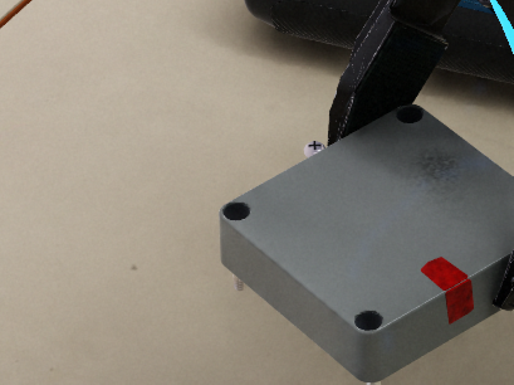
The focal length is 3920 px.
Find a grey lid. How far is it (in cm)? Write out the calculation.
Location: (373, 272)
Opposite edges: (274, 309), (507, 172)
Span in the image = sqrt((507 - 274)**2 + (309 - 172)**2) = 270 px
True span ~ 8.3 cm
Distance from the camera = focal length * true span / span in the image = 3920 * 8.3 / 270 = 120.5 cm
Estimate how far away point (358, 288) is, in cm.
115.7
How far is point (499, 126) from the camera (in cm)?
134.9
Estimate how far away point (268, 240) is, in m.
1.178
